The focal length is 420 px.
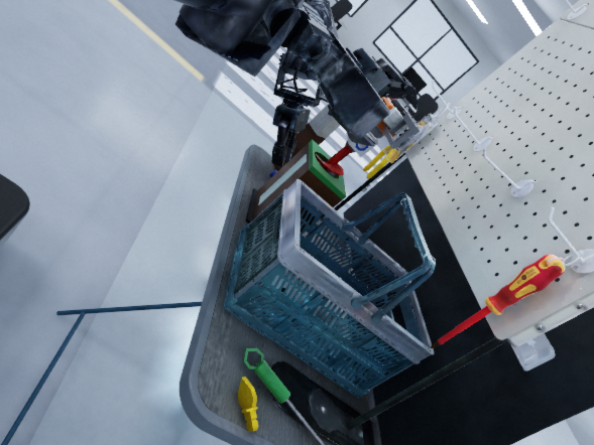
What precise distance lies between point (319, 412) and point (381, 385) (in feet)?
0.596

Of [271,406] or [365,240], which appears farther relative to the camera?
[365,240]

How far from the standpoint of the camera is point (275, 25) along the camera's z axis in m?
0.466

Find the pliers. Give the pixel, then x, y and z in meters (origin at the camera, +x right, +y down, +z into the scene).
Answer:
(391, 156), at (0.218, -0.152, 0.974)

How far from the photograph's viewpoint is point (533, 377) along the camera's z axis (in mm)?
540

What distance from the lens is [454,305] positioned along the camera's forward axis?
2.385 feet

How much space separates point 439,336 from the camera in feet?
2.332

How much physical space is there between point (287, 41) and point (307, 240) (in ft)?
1.225

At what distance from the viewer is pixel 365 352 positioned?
658 mm

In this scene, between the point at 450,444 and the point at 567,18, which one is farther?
the point at 567,18

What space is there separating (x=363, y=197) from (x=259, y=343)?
0.683m

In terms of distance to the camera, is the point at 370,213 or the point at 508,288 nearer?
the point at 508,288

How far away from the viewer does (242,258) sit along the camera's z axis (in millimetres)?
680

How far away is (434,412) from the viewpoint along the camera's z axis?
24.86 inches

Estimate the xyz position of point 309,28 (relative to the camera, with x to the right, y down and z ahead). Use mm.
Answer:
(13, -212, 460)

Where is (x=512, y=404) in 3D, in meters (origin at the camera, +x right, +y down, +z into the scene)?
(0.272, 0.229, 0.538)

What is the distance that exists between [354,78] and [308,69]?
0.422 metres

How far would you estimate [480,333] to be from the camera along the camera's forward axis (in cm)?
64.9
